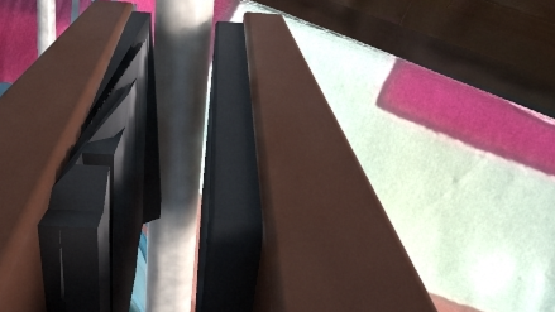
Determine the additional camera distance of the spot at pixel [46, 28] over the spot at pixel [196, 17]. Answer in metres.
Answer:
~0.115 meters
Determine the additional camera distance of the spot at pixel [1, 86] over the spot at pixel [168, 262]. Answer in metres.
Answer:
~0.126 meters
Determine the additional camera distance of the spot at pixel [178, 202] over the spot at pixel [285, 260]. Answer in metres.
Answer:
~0.044 meters
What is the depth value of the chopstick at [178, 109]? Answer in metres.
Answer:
~0.065 meters
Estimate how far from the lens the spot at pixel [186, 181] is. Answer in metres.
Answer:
~0.071 meters
